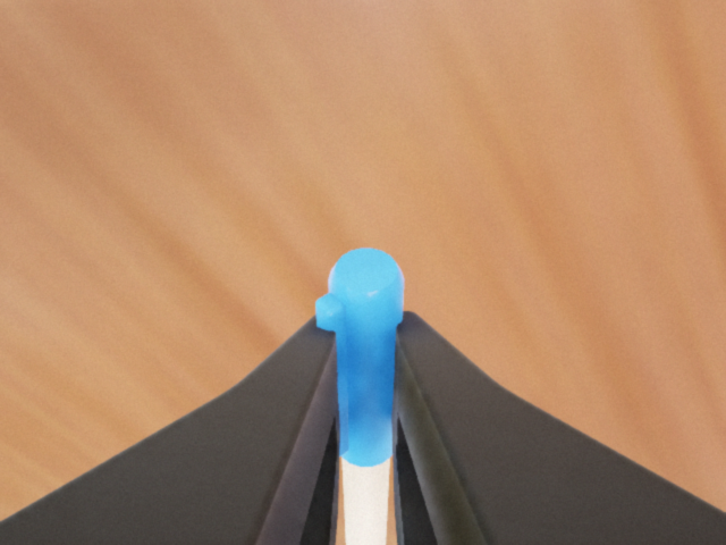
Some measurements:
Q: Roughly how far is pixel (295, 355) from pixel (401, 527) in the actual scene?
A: 2.6cm
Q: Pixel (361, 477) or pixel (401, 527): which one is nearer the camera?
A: pixel (401, 527)
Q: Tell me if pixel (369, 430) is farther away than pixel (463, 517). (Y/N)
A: Y
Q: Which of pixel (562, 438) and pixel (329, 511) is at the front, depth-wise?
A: pixel (562, 438)
